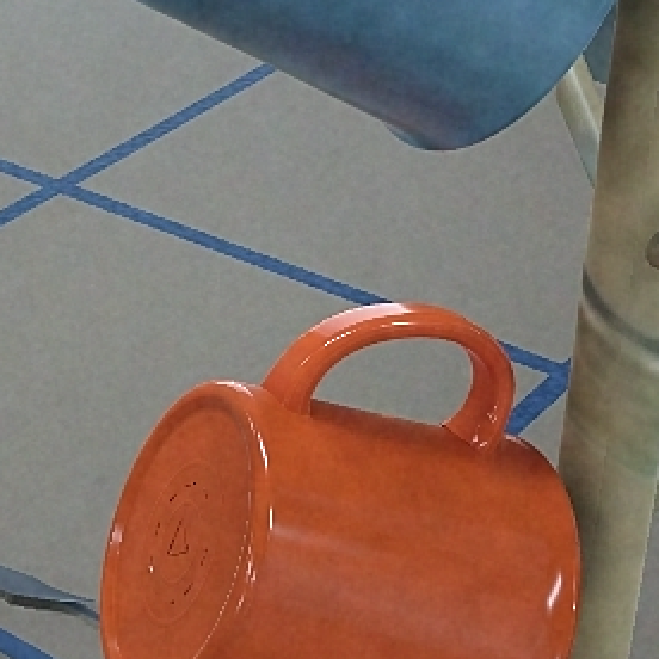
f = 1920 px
Check whether the distance from the camera to the orange cup at column 447, row 643 exceeds 0.8 m. no
Check whether the distance from the camera to the surface at column 196, row 82 exceeds 2 m. no
Check whether the distance from the camera to the surface at column 488, row 356 exceeds 0.9 m. no
Check whether the distance from the camera to the surface at column 170, row 414 exceeds 0.2 m. yes
Check whether the distance from the camera to the surface at column 99, row 371 exceeds 0.3 m. yes
Check whether the distance from the camera to the surface at column 629, row 251 exceeds 0.5 m. no
depth from camera for the surface at column 390, row 199
Measure in meters. 0.809
